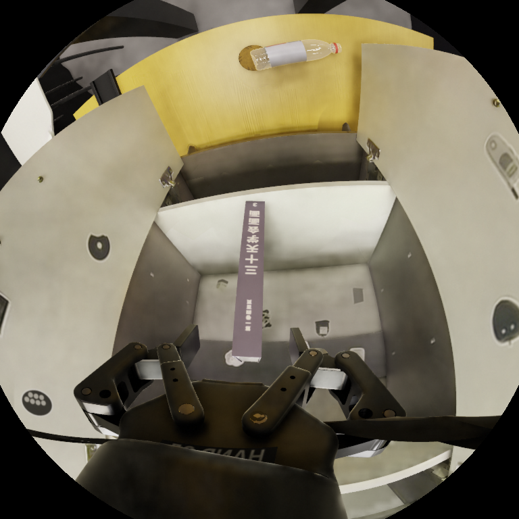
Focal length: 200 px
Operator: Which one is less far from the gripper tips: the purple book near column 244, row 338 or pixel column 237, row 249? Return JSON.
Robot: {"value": "purple book near column 244, row 338"}
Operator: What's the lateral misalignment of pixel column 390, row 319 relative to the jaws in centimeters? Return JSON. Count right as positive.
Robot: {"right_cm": 30.8}
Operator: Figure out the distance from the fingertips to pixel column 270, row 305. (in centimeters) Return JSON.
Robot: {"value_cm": 36.9}
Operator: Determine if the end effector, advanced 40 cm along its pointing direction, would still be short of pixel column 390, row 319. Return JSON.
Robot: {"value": false}
